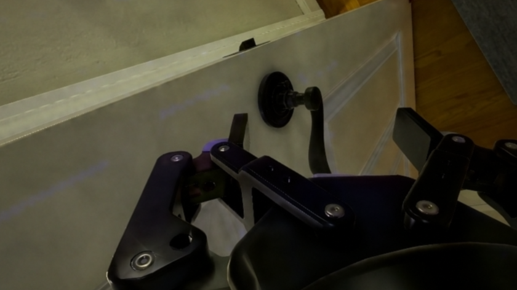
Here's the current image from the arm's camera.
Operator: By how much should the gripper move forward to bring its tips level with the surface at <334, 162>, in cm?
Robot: 23 centimeters
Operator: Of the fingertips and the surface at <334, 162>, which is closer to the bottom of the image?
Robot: the surface at <334, 162>
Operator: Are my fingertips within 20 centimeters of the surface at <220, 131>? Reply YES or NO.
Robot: YES
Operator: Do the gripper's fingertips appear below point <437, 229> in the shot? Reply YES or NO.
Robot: NO
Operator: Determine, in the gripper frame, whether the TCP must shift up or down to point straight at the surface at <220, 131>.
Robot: down
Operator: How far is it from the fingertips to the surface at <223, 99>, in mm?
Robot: 110 millimeters
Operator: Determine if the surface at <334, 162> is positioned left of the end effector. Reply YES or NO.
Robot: NO
